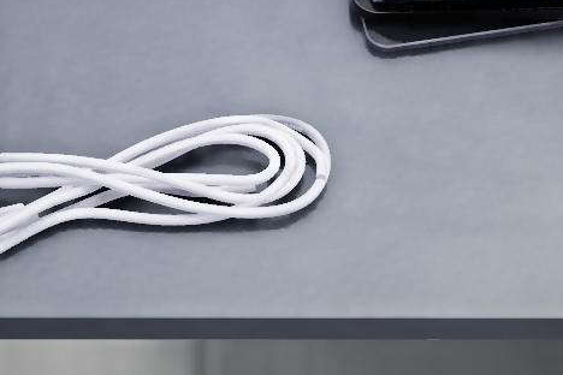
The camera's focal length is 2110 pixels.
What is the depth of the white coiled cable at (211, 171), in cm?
84.5
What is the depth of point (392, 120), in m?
0.873
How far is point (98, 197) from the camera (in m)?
0.841
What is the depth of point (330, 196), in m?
0.852
